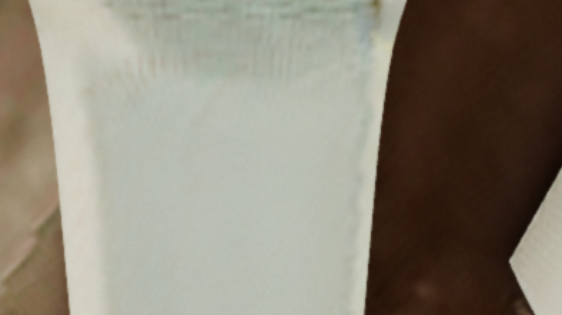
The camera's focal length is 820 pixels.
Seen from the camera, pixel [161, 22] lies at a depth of 0.12 m.
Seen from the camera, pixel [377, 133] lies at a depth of 0.14 m.
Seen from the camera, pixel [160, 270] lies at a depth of 0.15 m.
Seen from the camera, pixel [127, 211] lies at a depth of 0.14 m.
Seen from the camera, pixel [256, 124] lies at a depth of 0.14 m.
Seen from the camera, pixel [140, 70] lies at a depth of 0.13 m.
